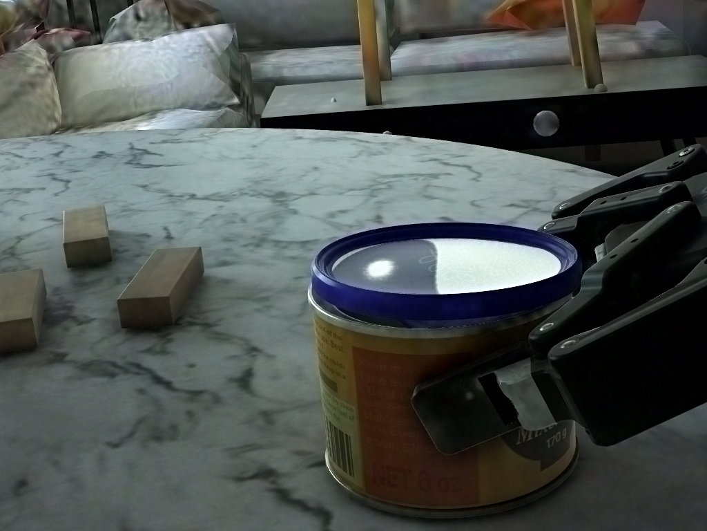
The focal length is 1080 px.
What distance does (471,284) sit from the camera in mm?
327

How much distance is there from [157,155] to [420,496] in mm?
592

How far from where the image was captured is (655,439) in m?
0.364

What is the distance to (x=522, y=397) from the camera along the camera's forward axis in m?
0.287

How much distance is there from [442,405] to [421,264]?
2.37 inches

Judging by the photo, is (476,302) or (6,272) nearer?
(476,302)

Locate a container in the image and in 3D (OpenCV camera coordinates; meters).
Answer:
(392, 278), at (0.012, 0.004, 0.338)

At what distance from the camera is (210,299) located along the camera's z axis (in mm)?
534

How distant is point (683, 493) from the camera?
331mm

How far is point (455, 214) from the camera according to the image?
0.637 meters

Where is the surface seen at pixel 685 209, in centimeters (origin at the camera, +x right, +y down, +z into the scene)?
(9.5, -1.6, 30.9)

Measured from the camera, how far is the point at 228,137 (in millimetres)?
914

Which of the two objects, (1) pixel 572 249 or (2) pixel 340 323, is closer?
(2) pixel 340 323

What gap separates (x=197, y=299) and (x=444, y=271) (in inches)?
8.73

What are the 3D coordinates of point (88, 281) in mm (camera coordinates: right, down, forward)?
(-142, 8, 579)

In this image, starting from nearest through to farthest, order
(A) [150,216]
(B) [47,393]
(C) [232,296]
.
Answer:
(B) [47,393]
(C) [232,296]
(A) [150,216]

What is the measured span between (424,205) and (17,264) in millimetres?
242

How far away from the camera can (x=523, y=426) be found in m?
0.292

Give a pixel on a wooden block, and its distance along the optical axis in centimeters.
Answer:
(94, 236), 60.3 centimeters
